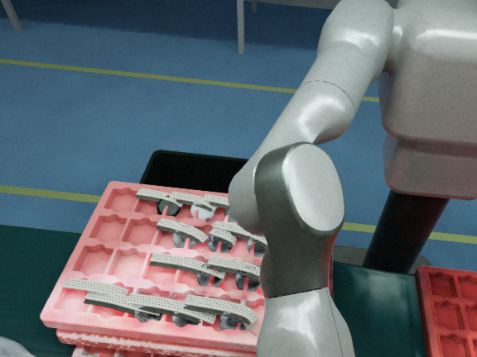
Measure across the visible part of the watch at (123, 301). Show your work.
Real size ≈ 19.3 cm
Endpoints: (65, 282), (162, 315)
Size in pixels = sqrt((162 - 65)^2 + (315 - 282)^2) = 102 px
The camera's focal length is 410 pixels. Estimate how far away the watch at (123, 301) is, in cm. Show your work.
Distance from the camera = focal length * real size / size in pixels = 410 * 19.3 / 102 = 77.6 cm
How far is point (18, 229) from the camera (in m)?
1.011
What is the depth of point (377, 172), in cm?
229.4
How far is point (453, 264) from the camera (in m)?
1.927
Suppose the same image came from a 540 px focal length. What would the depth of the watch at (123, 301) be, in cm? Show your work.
Distance from the camera = focal length * real size / size in pixels = 540 * 19.3 / 102 = 102.2 cm
